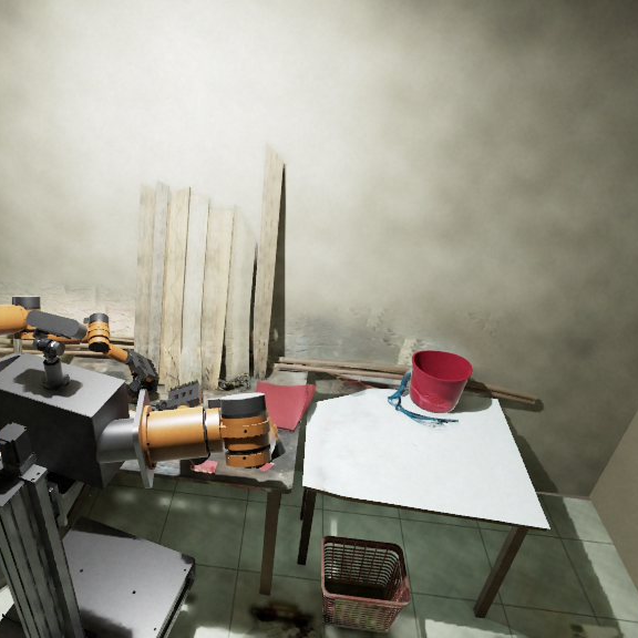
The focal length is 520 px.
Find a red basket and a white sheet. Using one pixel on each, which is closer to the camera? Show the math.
Red basket: at (352, 594), depth ≈ 235.9 cm
White sheet: at (444, 471), depth ≈ 206.0 cm
Depths: 206.0 < 235.9
Closer to the camera: white sheet
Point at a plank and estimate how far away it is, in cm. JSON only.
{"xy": [148, 230], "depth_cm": 218.9}
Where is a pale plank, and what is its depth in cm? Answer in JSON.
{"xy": [195, 229], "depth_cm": 217.9}
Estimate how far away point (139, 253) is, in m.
2.204
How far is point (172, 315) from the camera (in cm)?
223.4
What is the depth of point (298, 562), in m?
2.470
